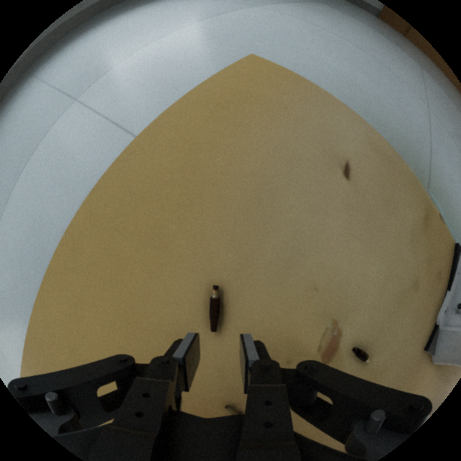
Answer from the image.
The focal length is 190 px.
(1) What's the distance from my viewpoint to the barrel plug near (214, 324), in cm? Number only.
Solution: 15.0
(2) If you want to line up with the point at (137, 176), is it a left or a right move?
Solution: left
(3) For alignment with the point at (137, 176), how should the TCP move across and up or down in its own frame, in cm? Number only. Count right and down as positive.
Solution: -9.1, -14.2
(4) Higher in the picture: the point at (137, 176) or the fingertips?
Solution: the point at (137, 176)
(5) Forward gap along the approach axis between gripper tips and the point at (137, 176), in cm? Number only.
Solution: 5.8
